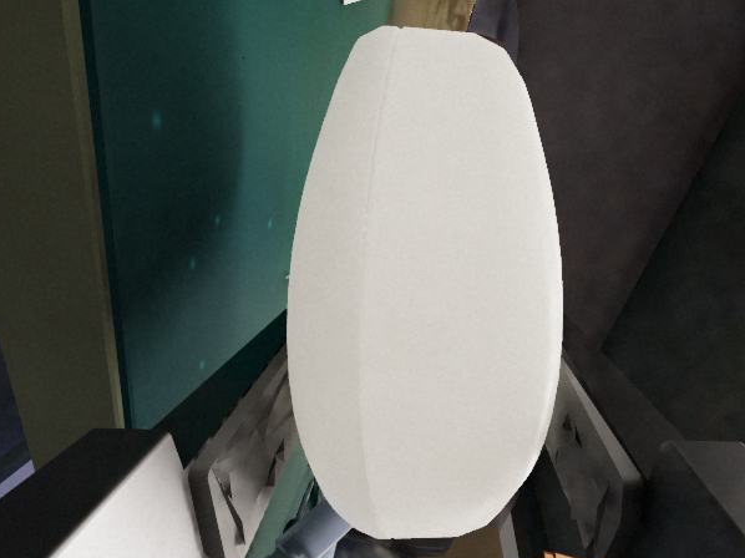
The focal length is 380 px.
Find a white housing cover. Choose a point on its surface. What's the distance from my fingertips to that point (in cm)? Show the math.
Where the fingertips would meet: at (424, 351), depth ≈ 7.4 cm
White housing cover: at (313, 381), depth ≈ 4.3 cm
Forward = object depth − fingertip depth = 4.3 − 7.4 = -3.1 cm
Right of the fingertips ≈ -1.2 cm
Down from the fingertips ≈ 0.2 cm
Straight-line distance = √(forward² + right² + down²) = √((-3.1)² + (-1.2)² + 0.2²) = 3.3 cm
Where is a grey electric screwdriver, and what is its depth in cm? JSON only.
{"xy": [322, 526], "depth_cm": 29.9}
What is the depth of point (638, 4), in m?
0.566
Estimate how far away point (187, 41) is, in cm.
9.2
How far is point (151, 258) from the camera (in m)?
0.099
